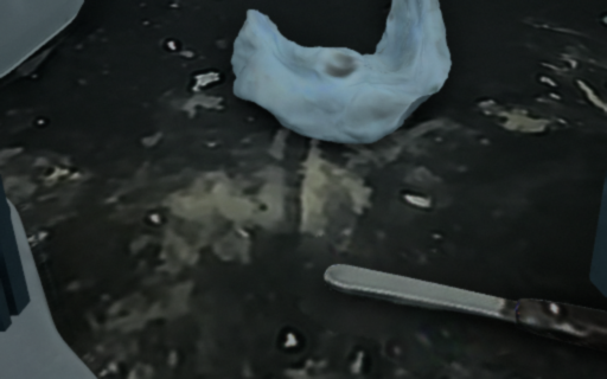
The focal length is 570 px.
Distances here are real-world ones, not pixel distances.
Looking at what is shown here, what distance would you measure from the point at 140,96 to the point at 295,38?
0.217 feet

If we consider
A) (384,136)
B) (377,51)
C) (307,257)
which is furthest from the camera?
(377,51)

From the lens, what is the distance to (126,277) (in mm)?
174

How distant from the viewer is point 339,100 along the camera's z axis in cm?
18.6

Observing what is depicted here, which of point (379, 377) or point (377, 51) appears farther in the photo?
point (377, 51)

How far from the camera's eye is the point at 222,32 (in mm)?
235

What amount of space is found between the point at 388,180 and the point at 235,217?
0.171 ft

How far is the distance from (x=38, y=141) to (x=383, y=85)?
12.5 centimetres

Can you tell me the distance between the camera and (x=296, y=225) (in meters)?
0.182

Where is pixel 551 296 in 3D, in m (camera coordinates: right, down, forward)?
(0.072, 0.031, 0.165)

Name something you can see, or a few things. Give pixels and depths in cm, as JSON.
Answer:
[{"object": "knife", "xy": [352, 282], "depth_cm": 16.6}]

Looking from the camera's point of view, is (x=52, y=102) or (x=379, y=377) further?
(x=52, y=102)

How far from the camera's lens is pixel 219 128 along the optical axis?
206mm

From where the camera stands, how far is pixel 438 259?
0.173m

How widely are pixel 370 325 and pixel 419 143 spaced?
69mm

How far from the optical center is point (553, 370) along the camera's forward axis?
15.3 cm

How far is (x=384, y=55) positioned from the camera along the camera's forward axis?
8.64 inches

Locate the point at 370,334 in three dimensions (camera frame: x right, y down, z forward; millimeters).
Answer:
(19, 41, 161)
